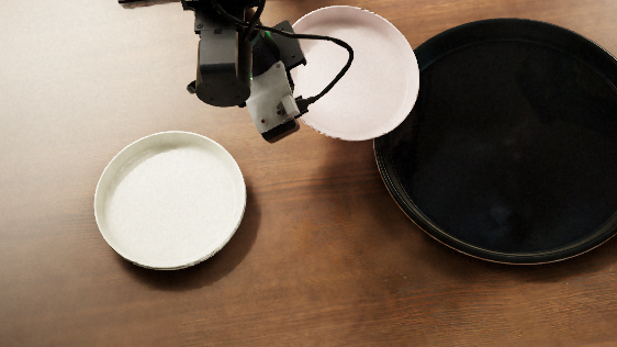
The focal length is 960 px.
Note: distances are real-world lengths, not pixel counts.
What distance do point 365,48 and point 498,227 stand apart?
288 millimetres

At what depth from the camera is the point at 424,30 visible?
1324 millimetres

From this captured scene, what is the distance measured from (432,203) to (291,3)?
14.56 inches

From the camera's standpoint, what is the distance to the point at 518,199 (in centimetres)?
118.8

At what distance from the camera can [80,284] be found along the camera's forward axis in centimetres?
118.0

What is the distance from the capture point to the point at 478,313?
112.6 cm

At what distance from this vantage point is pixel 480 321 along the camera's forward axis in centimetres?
112.1

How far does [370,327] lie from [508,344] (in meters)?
0.162

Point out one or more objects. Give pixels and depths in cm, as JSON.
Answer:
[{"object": "black round tray", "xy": [517, 165], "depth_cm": 121.1}]

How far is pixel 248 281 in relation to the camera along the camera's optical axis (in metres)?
1.166

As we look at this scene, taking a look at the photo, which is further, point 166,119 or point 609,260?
point 166,119

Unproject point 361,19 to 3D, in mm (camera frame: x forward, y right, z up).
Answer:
(1247, 69, 201)

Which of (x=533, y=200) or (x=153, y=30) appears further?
(x=153, y=30)

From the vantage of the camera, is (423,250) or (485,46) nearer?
(423,250)

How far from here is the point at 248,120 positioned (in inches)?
50.16

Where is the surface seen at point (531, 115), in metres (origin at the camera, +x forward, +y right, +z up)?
(1.244, 0.293, 0.076)

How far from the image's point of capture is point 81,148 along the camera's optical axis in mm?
1271

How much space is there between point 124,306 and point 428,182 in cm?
40.2
